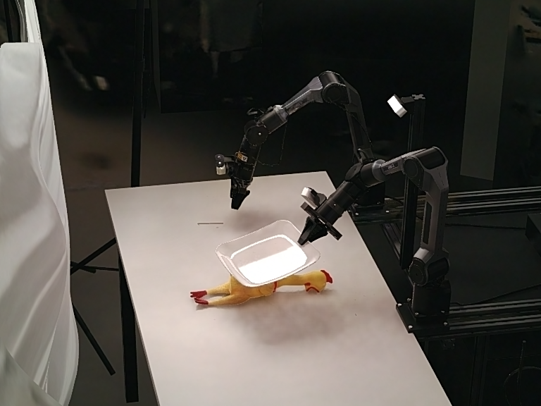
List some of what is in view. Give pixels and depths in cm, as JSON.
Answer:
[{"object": "yellow rubber chicken", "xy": [320, 276], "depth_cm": 351.4}, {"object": "white plate", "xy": [287, 258], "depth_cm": 341.5}]

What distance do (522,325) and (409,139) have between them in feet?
1.895

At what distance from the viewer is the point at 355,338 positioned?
10.938 ft

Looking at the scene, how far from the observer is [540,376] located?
373.2 cm

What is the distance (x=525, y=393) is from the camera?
375.4 cm

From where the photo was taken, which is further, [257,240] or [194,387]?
[257,240]

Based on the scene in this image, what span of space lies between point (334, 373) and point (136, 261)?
75.5 centimetres

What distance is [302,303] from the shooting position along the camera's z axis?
3.480 metres

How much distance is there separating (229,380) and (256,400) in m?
0.102

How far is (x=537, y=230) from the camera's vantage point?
3.769m

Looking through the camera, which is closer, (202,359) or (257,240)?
(202,359)

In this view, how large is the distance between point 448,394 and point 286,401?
98.1cm

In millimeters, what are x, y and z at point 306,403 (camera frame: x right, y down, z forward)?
(84, 475, 3090)

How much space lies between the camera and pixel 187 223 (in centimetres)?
386.1

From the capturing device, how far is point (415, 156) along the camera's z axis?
321.7cm

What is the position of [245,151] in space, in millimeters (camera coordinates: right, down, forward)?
(-72, -149, 3748)

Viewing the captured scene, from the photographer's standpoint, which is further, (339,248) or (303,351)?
(339,248)

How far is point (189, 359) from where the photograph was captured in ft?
10.651
